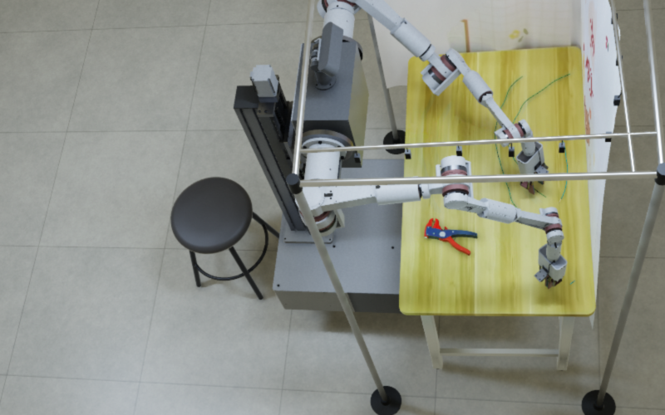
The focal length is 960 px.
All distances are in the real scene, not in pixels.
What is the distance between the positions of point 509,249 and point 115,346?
69.87 inches

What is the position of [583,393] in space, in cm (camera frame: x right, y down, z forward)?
(92.6, 68.7, 358.5)

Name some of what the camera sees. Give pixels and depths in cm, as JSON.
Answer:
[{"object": "stool", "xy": [208, 221], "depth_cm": 364.9}]

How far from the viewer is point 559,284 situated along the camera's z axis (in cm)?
301.5

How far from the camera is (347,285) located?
3.50 m

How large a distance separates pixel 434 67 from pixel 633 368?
4.625 ft

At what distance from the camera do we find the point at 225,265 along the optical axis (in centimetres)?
407.7

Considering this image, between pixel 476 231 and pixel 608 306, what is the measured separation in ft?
2.88

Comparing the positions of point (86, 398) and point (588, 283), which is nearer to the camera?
point (588, 283)

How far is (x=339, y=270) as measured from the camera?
3.54m

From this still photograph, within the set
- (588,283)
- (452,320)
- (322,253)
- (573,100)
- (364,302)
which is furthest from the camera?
(452,320)

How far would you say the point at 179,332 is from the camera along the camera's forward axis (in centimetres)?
396.9

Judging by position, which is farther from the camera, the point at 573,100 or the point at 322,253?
the point at 573,100

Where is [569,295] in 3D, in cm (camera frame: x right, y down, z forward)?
(73.1, 27.3, 299.2)

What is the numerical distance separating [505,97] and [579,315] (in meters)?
0.82

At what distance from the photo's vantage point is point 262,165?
3.19m

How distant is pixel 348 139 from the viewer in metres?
2.75

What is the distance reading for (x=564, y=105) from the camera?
330.3cm
